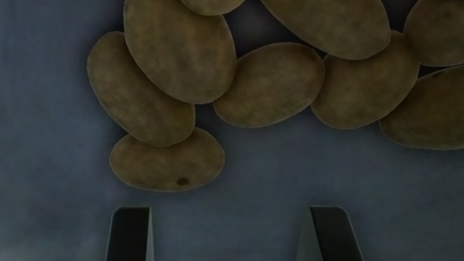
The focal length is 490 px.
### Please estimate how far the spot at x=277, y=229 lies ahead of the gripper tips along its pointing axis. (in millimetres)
12 millimetres

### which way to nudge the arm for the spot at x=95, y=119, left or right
Left

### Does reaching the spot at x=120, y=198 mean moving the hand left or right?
Left

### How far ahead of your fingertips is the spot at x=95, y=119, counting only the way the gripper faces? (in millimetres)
12 millimetres

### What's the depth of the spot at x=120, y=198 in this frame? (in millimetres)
106 millimetres

